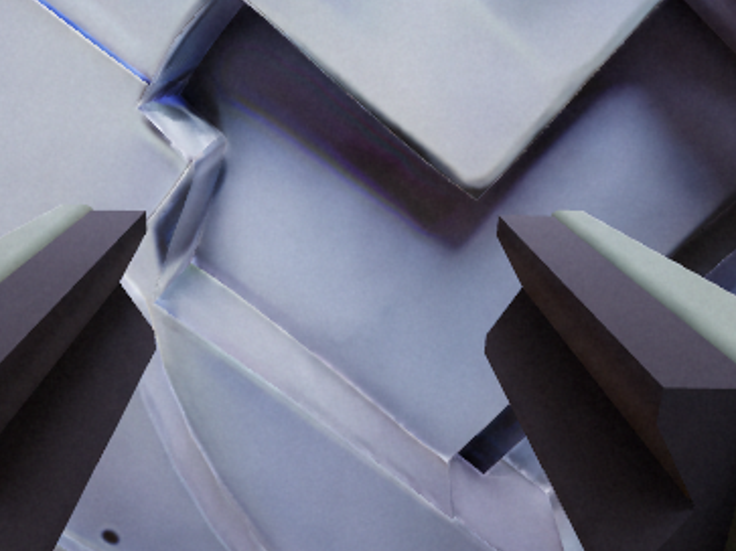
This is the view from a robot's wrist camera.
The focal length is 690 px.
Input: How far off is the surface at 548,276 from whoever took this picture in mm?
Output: Roughly 77 millimetres from the viewpoint.
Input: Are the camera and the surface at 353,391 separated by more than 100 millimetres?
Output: yep
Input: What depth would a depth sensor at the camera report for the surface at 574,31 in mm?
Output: Roughly 165 millimetres.
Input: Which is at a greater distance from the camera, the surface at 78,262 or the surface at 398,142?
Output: The surface at 398,142.
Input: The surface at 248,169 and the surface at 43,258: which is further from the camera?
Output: Farther: the surface at 248,169
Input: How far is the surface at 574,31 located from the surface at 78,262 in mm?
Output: Roughly 134 millimetres.
